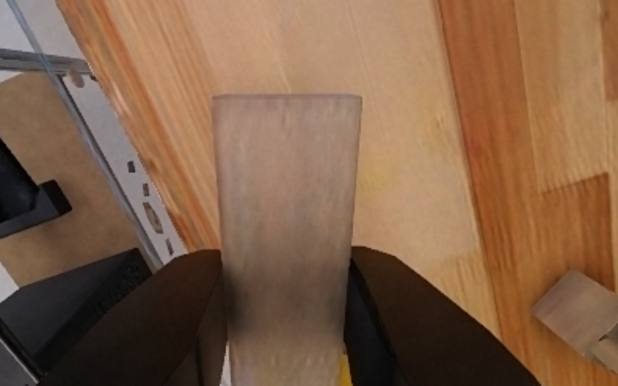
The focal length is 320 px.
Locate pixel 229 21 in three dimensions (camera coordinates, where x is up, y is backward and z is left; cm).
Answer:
(6.8, -12.2, 3.2)

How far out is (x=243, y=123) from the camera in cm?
5.9

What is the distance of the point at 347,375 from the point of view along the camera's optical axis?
6.47 inches

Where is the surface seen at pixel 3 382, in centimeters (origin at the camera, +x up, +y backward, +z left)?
(-9.4, -14.6, 15.3)

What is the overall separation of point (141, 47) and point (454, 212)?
15.5cm

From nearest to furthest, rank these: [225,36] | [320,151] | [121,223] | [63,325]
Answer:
[320,151], [225,36], [63,325], [121,223]

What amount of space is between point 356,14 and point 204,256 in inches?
4.30

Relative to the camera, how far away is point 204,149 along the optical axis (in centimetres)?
13.8

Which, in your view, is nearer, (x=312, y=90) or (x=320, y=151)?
(x=320, y=151)

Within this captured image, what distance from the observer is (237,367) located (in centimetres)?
7.8

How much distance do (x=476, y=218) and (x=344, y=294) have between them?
0.111 m

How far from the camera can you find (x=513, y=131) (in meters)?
0.146

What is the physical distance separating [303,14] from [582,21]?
0.109 metres

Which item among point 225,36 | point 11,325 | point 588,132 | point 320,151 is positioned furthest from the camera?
point 11,325

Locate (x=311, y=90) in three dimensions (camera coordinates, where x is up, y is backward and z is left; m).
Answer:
(0.043, -0.133, 0.000)

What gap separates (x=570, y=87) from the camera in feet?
0.465

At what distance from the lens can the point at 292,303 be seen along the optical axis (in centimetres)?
7.3

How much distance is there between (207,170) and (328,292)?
0.091 m

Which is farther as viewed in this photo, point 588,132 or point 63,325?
point 63,325

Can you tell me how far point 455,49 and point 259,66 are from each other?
0.079m

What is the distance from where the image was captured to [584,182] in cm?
15.6

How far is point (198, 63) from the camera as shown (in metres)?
0.126

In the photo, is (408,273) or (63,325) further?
(63,325)
